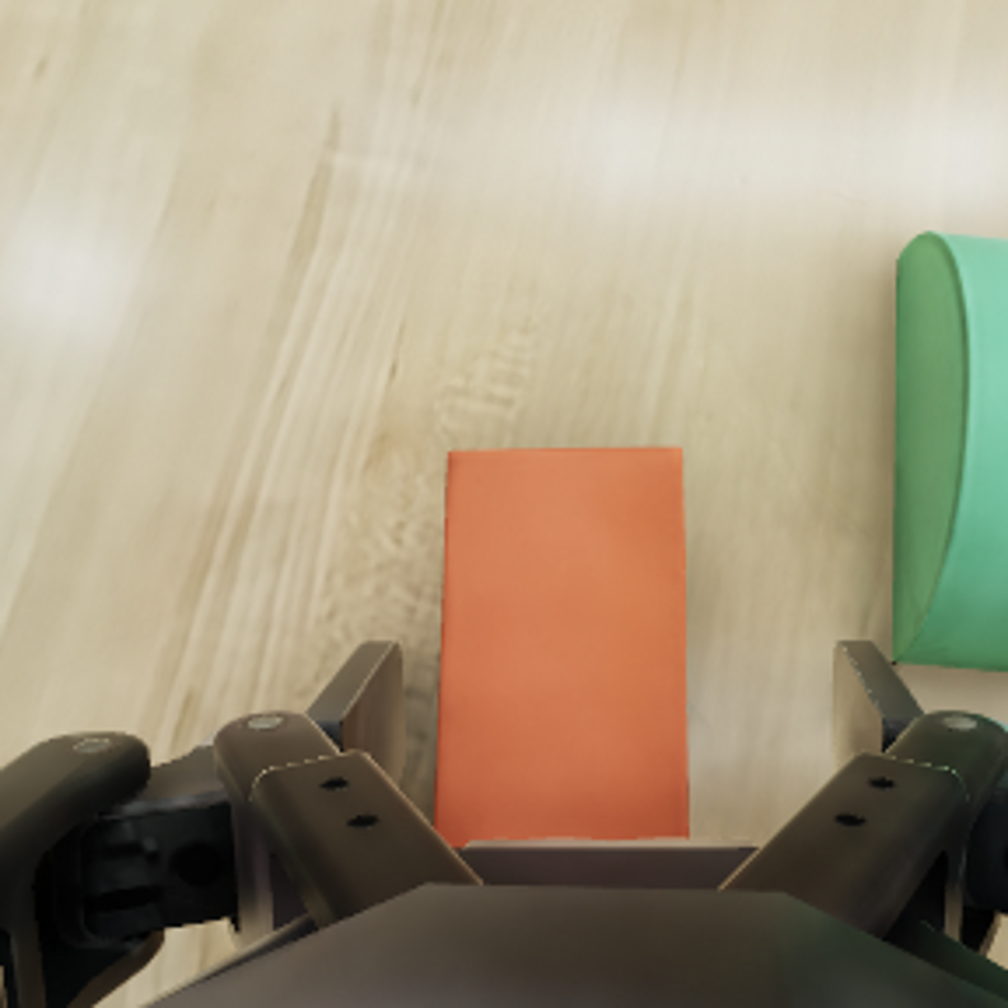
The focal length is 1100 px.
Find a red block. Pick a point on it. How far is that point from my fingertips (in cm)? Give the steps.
Where the fingertips would meet: at (617, 687), depth ~ 18.7 cm
Red block: at (582, 600), depth ~ 16.1 cm
Ahead = object depth - fingertip depth = 16.1 - 18.7 = -2.6 cm
Right of the fingertips ~ -0.5 cm
Down from the fingertips ~ -1.7 cm
Total distance = sqrt(ahead**2 + right**2 + down**2) = sqrt((-2.6)**2 + (-0.5)**2 + (-1.7)**2) = 3.1 cm
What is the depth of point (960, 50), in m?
0.23
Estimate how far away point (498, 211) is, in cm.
21.9
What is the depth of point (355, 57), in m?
0.23
